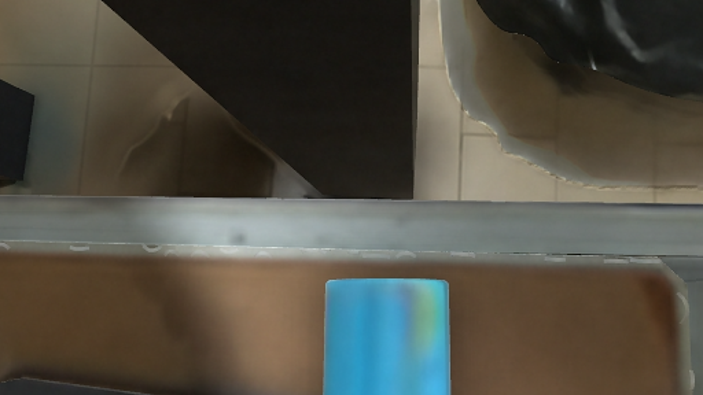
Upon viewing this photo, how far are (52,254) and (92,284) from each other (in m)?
0.010

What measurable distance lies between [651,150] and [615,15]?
406 mm

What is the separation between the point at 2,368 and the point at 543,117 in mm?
837

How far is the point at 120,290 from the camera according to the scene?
11.2cm

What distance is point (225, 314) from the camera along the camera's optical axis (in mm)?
109

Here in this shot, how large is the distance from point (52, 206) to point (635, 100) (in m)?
0.887

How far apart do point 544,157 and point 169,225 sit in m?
0.802

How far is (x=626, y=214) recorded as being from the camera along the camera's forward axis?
10.4cm

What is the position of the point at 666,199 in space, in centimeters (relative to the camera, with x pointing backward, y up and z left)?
(-81.2, -0.3, -47.1)

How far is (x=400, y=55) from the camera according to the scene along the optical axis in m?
0.298

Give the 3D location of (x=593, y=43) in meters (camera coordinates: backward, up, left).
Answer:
(-0.513, 0.145, -0.227)

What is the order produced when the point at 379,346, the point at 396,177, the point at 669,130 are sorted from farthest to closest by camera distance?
the point at 669,130
the point at 396,177
the point at 379,346

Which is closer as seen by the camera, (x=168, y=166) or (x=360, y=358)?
(x=360, y=358)

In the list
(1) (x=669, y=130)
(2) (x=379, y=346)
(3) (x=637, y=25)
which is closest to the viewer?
(2) (x=379, y=346)

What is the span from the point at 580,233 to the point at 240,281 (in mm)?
66

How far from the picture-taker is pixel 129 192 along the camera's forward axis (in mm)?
906

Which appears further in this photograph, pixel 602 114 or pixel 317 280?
pixel 602 114

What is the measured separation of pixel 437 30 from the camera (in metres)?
0.887

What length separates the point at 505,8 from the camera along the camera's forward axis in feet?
1.884

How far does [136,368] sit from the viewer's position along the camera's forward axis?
109 mm

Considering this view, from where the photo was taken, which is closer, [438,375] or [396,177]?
[438,375]

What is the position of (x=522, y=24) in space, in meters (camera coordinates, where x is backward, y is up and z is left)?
(-0.564, 0.177, -0.174)

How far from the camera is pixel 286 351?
106mm
